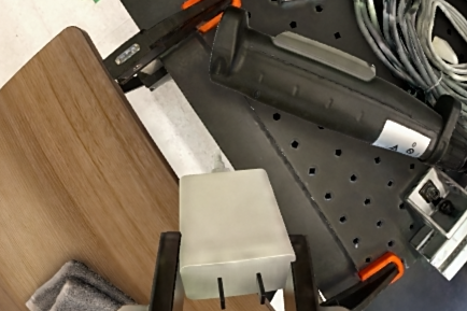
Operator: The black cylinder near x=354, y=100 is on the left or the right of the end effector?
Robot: right
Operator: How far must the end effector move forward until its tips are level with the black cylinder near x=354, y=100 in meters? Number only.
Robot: 0.098
